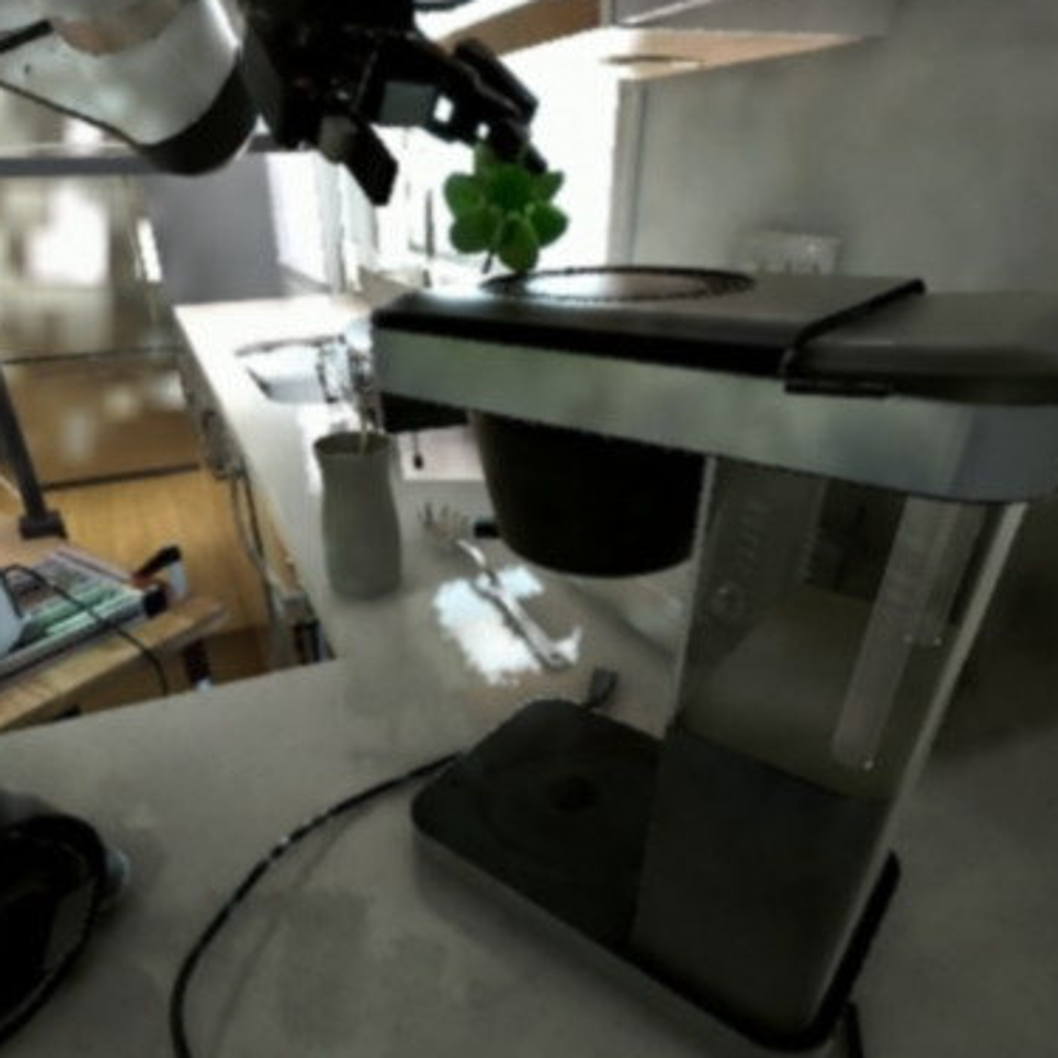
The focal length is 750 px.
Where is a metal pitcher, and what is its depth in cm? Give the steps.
Location: (345, 531)
Edges: (350, 431), (367, 600)
Size in pixels = √((367 - 350)² + (600 - 431)²) = 170 px
Physical size ≈ 17.8 cm
Depth = focal length × physical size / size in pixels = 750 × 17.8 / 170 = 78.5 cm
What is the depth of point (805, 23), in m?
0.716
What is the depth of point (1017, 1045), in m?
0.386
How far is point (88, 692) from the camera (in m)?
0.999
